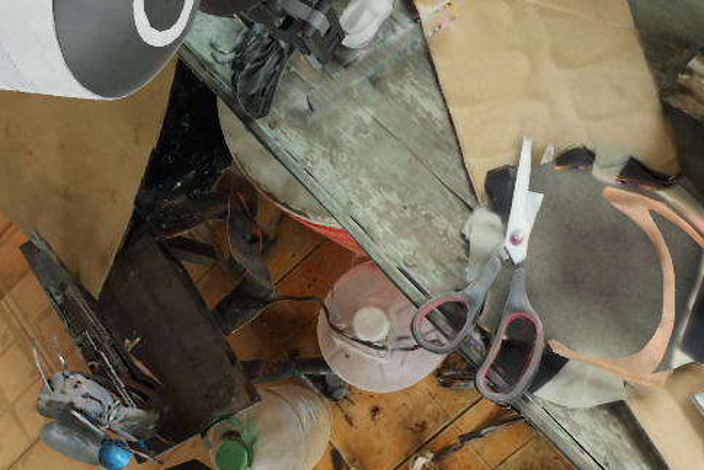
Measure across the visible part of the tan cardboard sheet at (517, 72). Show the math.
True span ≈ 13.8 cm
Edges: (445, 96), (636, 35)
Apparent span = √((636 - 445)² + (96 - 35)²) = 201 px
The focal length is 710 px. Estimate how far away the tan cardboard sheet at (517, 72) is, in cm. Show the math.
Distance = focal length · true span / apparent span = 710 · 13.8 / 201 = 48.7 cm
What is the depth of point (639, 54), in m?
0.496
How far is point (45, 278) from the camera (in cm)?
104.3
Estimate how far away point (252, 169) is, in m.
0.810
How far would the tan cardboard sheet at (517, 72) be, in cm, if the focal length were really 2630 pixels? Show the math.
Distance = focal length · true span / apparent span = 2630 · 13.8 / 201 = 180.6 cm
